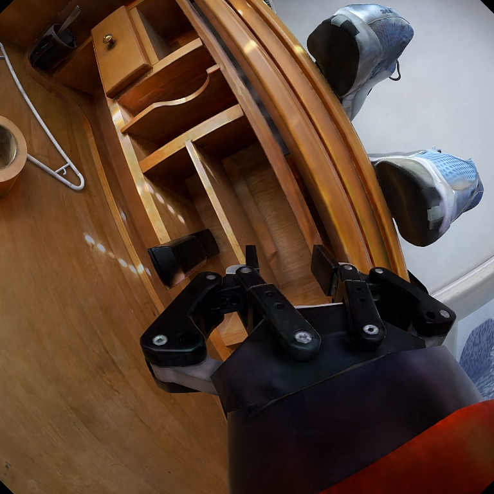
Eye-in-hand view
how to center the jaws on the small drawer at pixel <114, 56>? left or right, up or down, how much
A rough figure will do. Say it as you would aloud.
left: twenty-three centimetres and up: twenty-six centimetres
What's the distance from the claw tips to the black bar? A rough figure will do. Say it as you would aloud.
fourteen centimetres
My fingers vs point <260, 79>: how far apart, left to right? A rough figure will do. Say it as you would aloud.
left: one centimetre
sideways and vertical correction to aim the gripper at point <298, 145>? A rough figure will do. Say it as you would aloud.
right: two centimetres and up: eight centimetres
